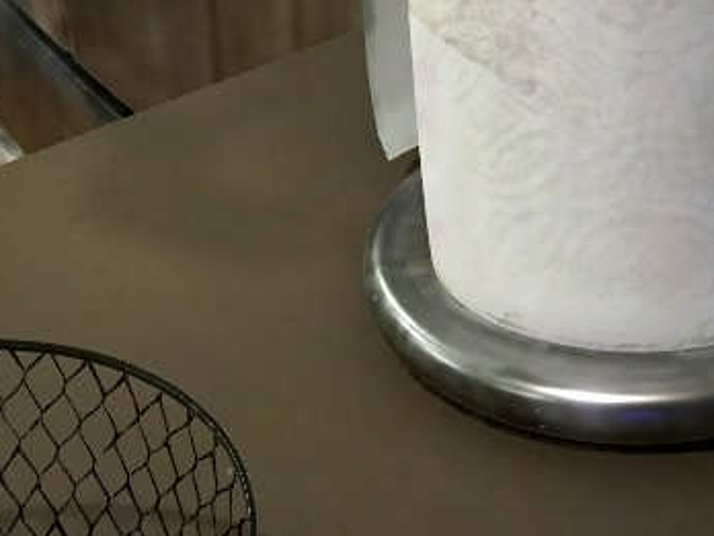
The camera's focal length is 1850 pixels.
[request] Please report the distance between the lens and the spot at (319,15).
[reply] About 38 in
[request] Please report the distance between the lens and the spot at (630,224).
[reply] About 22 in
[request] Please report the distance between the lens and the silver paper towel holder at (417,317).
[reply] About 24 in
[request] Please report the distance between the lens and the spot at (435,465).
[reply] About 23 in
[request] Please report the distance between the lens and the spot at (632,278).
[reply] About 22 in
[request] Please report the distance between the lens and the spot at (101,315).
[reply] About 26 in
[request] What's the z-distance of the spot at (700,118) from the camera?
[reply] About 21 in
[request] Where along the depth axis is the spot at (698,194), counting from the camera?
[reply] About 22 in
